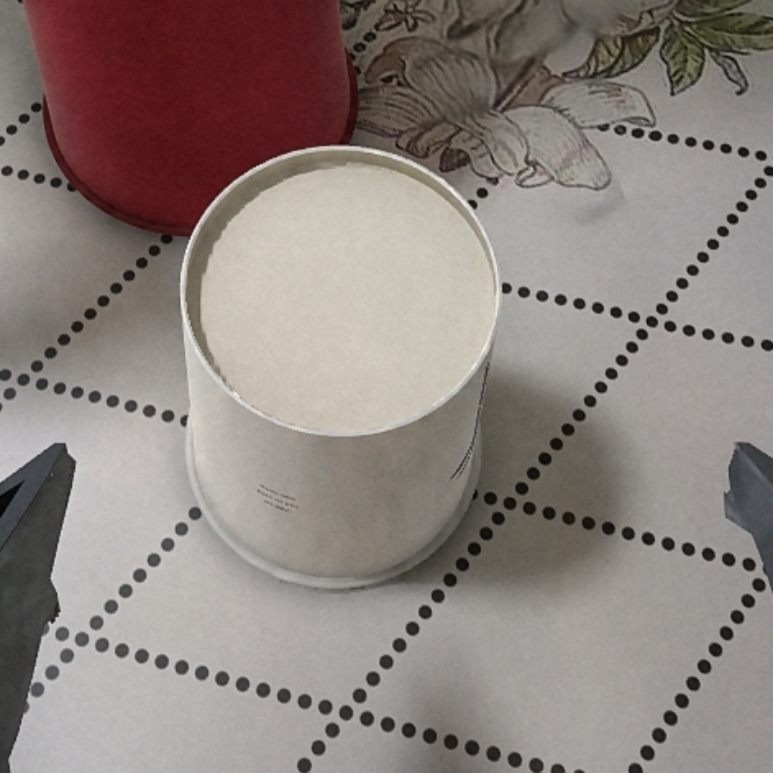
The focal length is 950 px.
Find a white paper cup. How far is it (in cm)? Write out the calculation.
Pixel: (306, 337)
Edge pixels: (187, 367), (489, 367)
Size in the image = 489 - 187 = 302 px
Real size ≈ 4.9 cm
Depth = focal length · real size / size in the image = 950 · 4.9 / 302 = 15.4 cm
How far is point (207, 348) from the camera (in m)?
0.155
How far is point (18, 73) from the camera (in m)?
0.276
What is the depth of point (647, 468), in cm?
23.6
